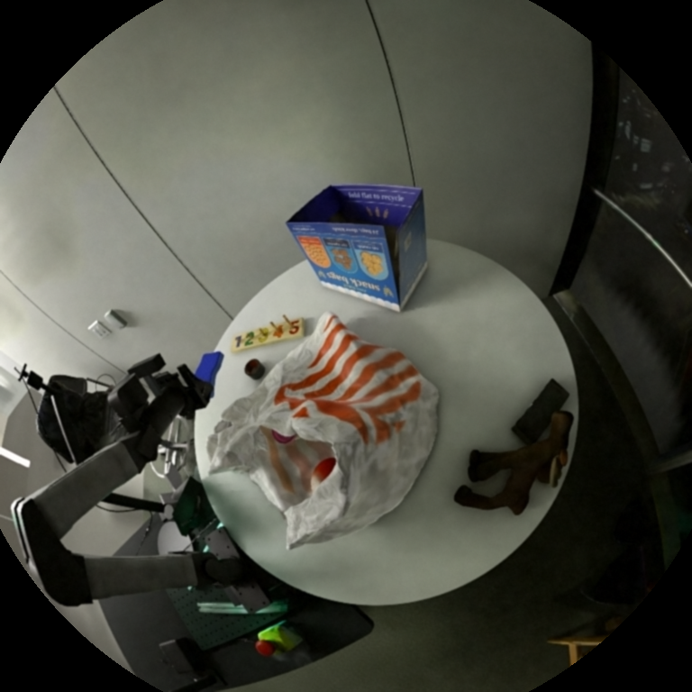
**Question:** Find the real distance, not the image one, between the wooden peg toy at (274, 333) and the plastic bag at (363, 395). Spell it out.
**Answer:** Thirteen inches.

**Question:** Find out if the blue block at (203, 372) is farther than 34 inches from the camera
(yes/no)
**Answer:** No.

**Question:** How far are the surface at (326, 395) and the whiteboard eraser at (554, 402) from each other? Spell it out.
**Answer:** Seventeen inches.

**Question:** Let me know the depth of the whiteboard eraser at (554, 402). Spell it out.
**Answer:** Fifteen inches.

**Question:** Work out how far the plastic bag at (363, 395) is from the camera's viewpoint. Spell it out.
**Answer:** Eighteen inches.

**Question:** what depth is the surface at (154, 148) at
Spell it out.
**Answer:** Twenty-two inches.

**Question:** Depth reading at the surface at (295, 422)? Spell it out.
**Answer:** Fourteen inches.

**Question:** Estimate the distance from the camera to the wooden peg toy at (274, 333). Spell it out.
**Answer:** Twenty-six inches.

